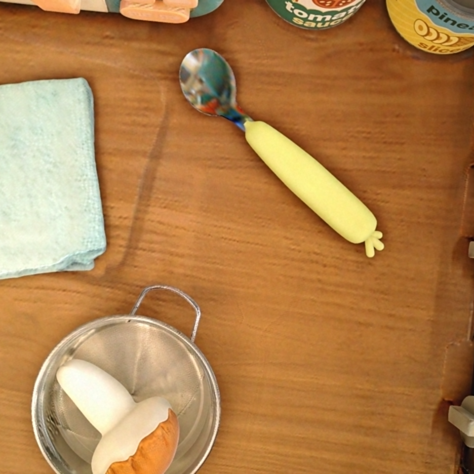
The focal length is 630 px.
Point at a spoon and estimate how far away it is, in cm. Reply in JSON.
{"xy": [200, 77], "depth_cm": 34.9}
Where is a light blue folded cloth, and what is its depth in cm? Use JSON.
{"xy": [27, 165], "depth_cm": 35.2}
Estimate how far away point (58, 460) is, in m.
0.335
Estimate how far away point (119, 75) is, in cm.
35.8
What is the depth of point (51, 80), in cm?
35.0
